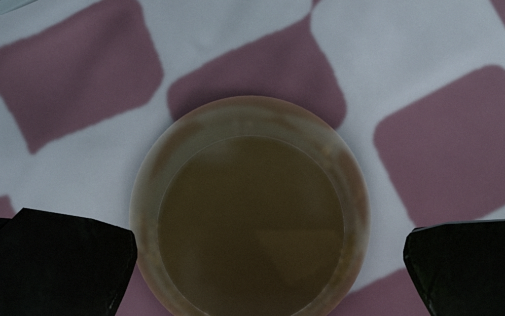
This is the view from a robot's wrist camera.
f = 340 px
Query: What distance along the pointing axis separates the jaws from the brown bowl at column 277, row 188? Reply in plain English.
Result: Still 0.017 metres.
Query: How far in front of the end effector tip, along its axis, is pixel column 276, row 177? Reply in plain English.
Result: I'd say 0.019 metres.
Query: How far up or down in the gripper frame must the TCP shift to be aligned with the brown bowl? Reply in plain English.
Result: Target offset 0.002 metres up.
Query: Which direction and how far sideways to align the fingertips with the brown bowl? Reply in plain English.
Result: About 0.004 metres right, I think.
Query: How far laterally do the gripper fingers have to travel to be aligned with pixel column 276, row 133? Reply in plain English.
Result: I'd say 0.004 metres right.
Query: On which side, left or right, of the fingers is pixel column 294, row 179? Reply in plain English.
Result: Confirmed: right.
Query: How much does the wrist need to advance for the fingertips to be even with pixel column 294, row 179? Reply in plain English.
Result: 0.019 metres along the approach axis.
